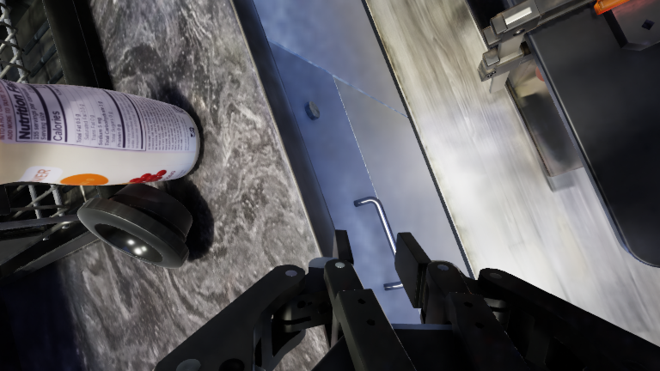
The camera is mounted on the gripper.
i need the depth for the spot at (x=341, y=225)
Options: 12.4 inches | 6.4 inches
12.4 inches

i need the depth for the white coffee creamer bottle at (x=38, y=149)
Options: 12.2 inches | 7.2 inches | 4.2 inches | 20.9 inches
7.2 inches

i need the depth for the spot at (x=640, y=216)
Options: 4.3 inches | 8.9 inches
8.9 inches

i need the depth for the spot at (x=79, y=140)
Options: 17.5 inches | 11.6 inches | 7.7 inches | 5.1 inches
7.7 inches

How far is the white coffee creamer bottle laterally from where the fingertips are?
Options: left by 7.7 inches | right by 7.7 inches
left by 7.7 inches

Tell me the horizontal and vertical moves to align the end effector with the spot at (x=79, y=140).
Options: left by 7.1 inches, then down by 2.1 inches | right by 7.1 inches, then down by 2.1 inches | left by 7.1 inches, then up by 2.1 inches | right by 7.1 inches, then up by 2.1 inches
left by 7.1 inches, then up by 2.1 inches

up or down, gripper frame, gripper line to the white coffee creamer bottle, how far
Options: down by 2.0 inches | up by 2.0 inches
up by 2.0 inches

Tell me if the tool tip is pointed at the spot at (x=341, y=225) with no more than 0.77 inches of miss.
Options: Yes | No
No

